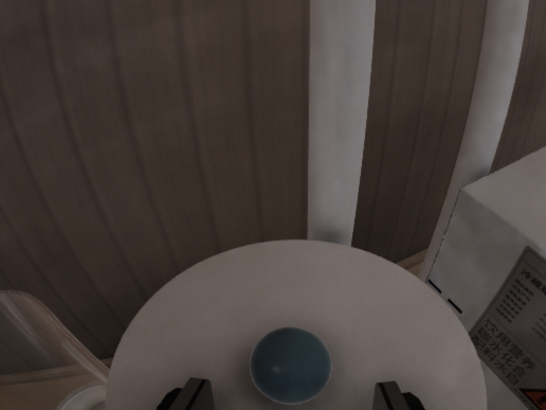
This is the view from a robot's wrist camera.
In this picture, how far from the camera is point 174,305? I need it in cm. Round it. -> 16
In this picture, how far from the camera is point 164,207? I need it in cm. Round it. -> 38
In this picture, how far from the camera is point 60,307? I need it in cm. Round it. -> 41
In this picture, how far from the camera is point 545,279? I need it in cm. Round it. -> 14
